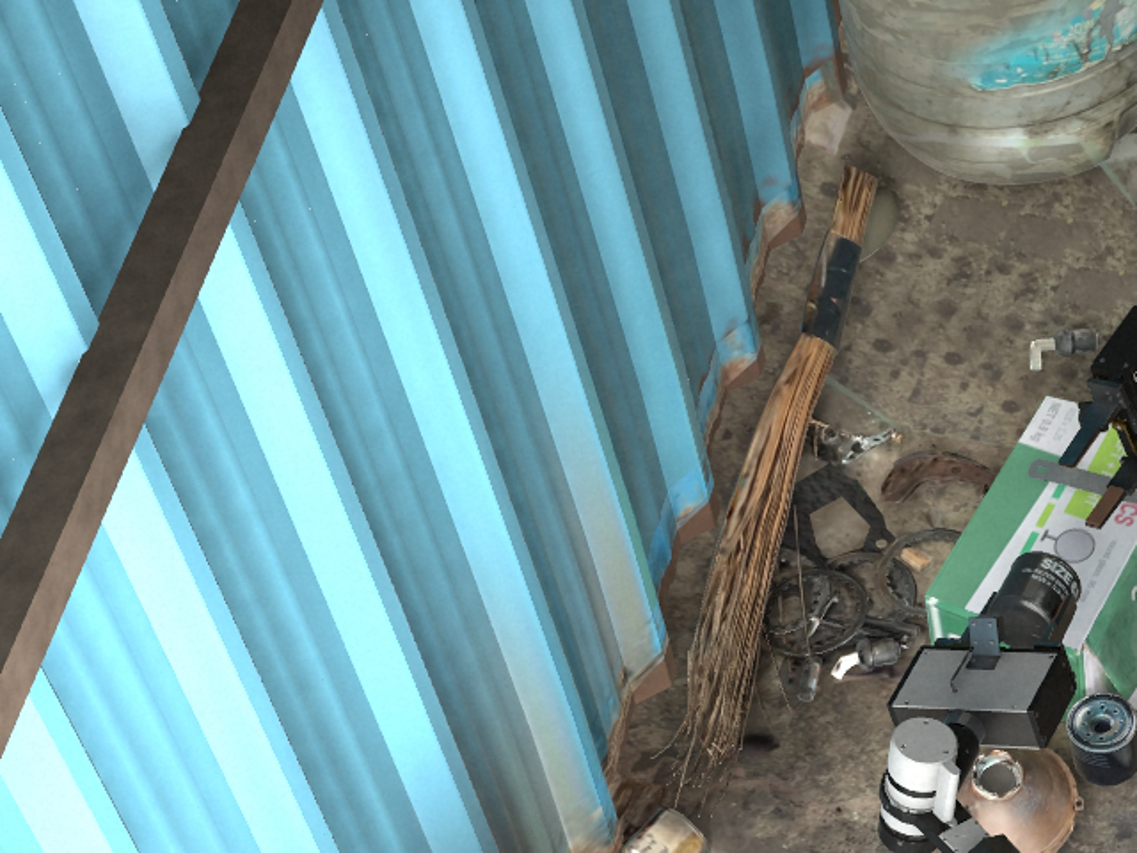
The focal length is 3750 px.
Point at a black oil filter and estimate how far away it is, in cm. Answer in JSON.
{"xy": [1113, 756], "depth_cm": 353.2}
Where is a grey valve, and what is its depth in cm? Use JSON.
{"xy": [1066, 342], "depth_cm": 390.6}
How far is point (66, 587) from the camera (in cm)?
238.6
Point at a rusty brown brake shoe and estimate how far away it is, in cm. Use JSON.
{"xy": [912, 468], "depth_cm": 386.1}
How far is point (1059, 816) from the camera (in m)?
3.53
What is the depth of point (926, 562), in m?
3.79
